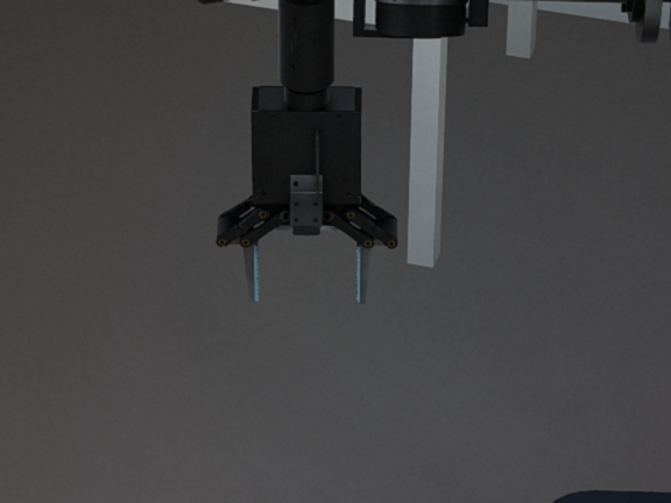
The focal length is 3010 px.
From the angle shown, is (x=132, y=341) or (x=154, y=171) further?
(x=154, y=171)

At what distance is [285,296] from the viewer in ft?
14.08

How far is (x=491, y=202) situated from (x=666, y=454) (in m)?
0.64

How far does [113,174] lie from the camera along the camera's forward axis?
14.938 ft

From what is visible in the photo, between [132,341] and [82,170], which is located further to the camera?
[82,170]

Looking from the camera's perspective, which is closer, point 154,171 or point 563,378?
point 563,378

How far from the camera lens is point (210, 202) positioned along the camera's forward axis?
176.86 inches

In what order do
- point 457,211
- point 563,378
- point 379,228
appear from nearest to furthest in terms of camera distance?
1. point 379,228
2. point 563,378
3. point 457,211

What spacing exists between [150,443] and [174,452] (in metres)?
0.04

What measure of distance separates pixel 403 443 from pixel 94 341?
0.48 metres

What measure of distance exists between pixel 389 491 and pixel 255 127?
1.48 meters

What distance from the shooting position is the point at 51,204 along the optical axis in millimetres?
4483

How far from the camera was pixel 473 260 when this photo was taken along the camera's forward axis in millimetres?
4372

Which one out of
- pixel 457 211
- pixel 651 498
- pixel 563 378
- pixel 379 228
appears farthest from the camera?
pixel 457 211

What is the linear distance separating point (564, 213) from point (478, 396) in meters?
0.48

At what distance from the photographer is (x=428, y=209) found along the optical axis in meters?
4.30

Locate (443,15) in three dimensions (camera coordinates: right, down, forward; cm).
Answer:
(9.8, -21.6, 275.2)

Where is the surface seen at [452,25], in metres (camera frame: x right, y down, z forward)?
(0.107, -0.208, 2.760)

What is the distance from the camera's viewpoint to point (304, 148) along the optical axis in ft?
8.30

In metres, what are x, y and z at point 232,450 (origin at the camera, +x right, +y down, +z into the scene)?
(-0.137, 0.264, 3.998)

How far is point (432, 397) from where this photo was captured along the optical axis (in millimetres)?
4098

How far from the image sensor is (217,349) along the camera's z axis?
418.4 centimetres

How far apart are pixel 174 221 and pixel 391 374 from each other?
48.9 cm
